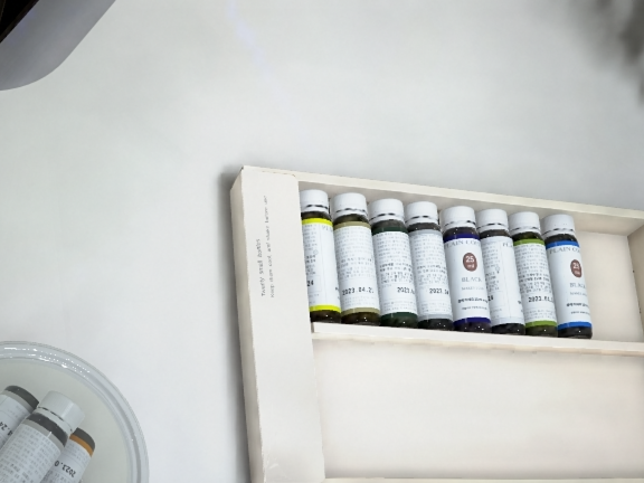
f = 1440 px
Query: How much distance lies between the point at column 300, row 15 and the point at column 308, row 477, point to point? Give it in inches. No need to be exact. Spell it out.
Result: twelve inches
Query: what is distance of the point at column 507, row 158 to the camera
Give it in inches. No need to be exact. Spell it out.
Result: thirty-seven inches
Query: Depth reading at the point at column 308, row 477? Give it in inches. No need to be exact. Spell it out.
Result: thirty inches
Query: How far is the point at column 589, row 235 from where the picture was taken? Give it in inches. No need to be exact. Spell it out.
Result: thirty-seven inches
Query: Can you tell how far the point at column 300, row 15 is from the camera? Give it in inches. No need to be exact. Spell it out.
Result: thirty-six inches
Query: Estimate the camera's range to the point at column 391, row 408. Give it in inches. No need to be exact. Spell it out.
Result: thirty-three inches
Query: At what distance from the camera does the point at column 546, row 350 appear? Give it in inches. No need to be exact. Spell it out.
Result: thirty-four inches
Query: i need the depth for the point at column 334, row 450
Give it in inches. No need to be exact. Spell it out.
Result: thirty-two inches
